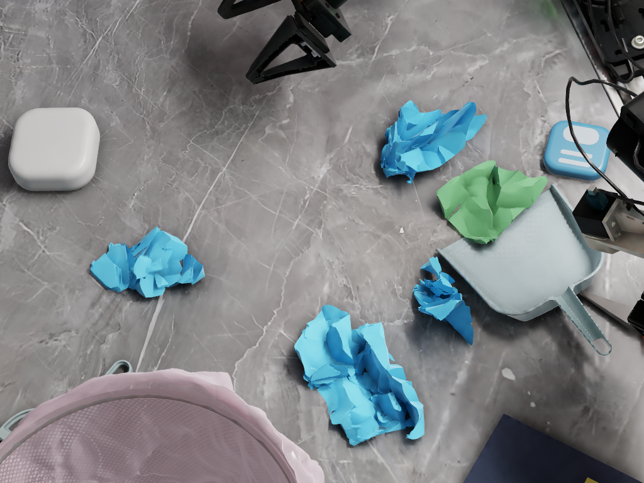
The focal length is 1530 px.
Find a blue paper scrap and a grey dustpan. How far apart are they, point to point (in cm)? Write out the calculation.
Blue paper scrap: pixel (424, 144), depth ≈ 147.0 cm
Grey dustpan: pixel (534, 282), depth ≈ 140.4 cm
Offset across the image ≈ 16.3 cm
Depth offset = 147.0 - 140.4 = 6.6 cm
Distance = sqrt(offset across the image^2 + depth offset^2) = sqrt(16.3^2 + 6.6^2) = 17.6 cm
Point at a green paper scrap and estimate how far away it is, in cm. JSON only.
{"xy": [502, 196], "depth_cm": 143.3}
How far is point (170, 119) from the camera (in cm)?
154.1
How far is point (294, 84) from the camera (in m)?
1.547
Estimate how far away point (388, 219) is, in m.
1.456
